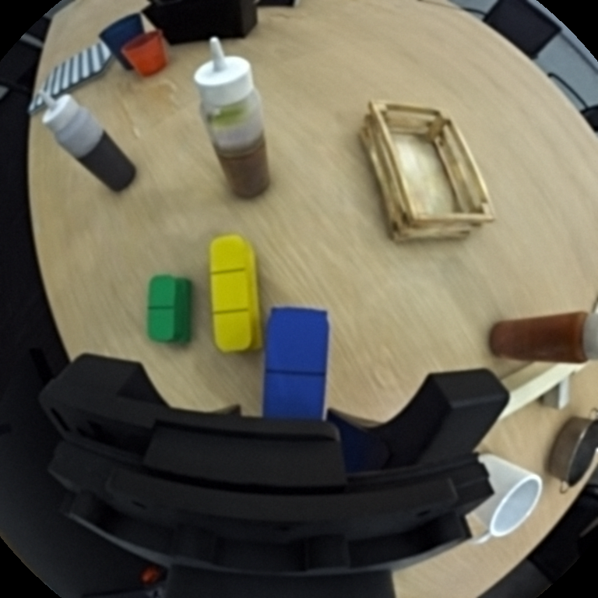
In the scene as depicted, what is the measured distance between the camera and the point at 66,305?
9.85 inches

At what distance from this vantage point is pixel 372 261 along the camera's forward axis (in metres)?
0.266

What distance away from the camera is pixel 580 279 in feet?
0.903

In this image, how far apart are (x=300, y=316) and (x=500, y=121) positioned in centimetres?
54.6

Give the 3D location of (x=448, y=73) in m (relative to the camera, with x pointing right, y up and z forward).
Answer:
(0.299, 0.450, 0.325)

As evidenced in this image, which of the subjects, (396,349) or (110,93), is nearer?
(396,349)

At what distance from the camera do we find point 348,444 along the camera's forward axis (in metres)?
0.099

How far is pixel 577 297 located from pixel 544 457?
274 millimetres

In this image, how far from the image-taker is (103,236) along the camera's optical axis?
263mm

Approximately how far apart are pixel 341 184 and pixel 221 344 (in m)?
0.213

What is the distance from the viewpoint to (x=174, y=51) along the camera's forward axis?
12.56 inches

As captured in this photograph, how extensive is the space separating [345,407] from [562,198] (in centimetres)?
55.5

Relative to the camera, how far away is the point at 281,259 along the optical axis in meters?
0.263

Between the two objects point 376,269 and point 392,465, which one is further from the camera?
point 376,269

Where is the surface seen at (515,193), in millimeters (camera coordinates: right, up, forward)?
(336, 164, 288)

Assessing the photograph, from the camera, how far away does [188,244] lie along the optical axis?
0.264 m

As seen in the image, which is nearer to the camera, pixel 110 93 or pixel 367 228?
pixel 367 228
